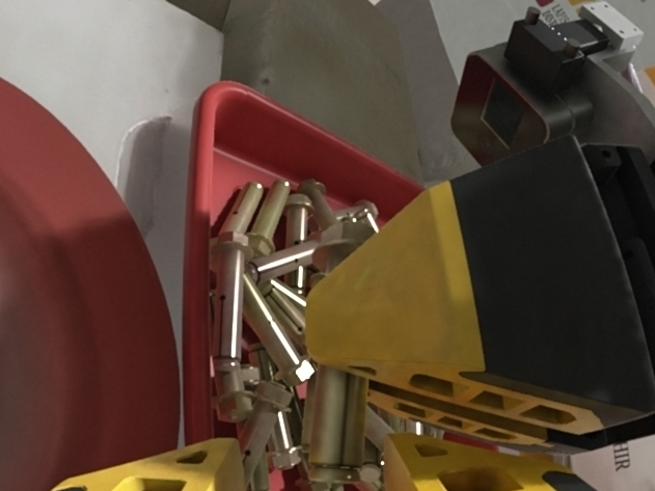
The spot at pixel (642, 230) — depth? Reply in plain English. It's roughly 8.9cm from the lens.
Quick sanity check: the spot at pixel (587, 437) more than 6cm out from the camera? True or false? True.
Between the spot at pixel (528, 380) and the metal bolt at pixel (345, 402), what's closest to the camera? Reply in plain English. The spot at pixel (528, 380) is in front.
Depth reading at the spot at pixel (536, 192)? Reply in plain English. Looks like 8.1cm.
How much more distant from the viewpoint is the spot at pixel (298, 430) than the spot at pixel (325, 372)? Reply in plain English. Depth difference is 11.0cm.
